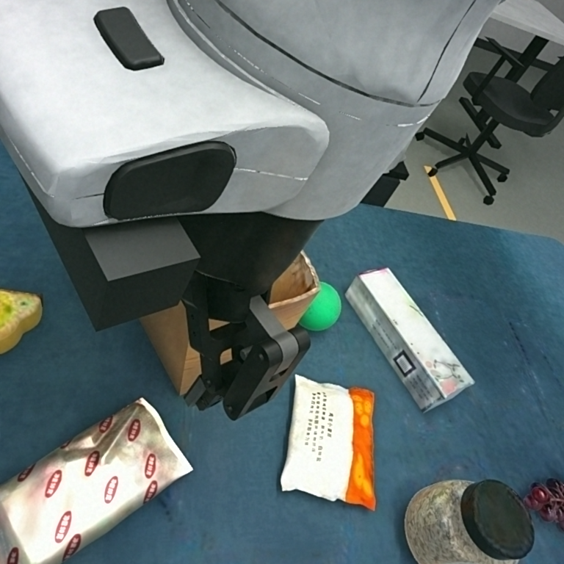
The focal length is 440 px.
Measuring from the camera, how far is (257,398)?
21.8 cm

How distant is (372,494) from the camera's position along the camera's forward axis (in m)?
0.448

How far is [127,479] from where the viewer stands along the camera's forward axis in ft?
1.218

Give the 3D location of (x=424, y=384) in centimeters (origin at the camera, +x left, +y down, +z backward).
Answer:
(-17.6, 12.6, -53.8)

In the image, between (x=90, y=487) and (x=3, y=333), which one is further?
(x=3, y=333)

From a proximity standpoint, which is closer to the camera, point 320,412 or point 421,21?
point 421,21

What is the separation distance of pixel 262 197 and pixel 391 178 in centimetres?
81.6

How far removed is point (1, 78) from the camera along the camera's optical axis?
3.67 inches

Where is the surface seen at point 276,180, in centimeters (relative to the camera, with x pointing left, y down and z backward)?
(0.2, -2.8, -11.9)

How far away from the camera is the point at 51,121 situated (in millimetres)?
89

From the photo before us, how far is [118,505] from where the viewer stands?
35.8cm

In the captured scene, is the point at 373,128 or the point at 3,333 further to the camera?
the point at 3,333

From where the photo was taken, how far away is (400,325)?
567 mm

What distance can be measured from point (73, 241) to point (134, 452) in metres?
0.330

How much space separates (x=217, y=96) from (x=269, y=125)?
0.045ft

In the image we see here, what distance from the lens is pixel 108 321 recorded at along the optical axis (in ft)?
0.385

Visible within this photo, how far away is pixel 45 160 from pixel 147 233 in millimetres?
31
